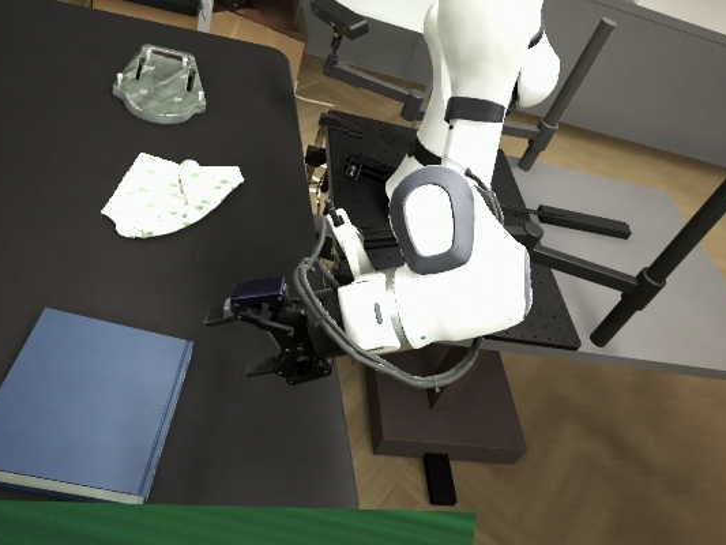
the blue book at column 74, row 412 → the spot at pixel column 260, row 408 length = 25 cm.
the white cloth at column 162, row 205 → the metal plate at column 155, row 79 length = 41 cm.
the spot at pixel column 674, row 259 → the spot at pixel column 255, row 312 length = 75 cm.
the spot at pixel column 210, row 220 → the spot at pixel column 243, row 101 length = 43 cm.
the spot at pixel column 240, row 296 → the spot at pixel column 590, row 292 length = 92 cm.
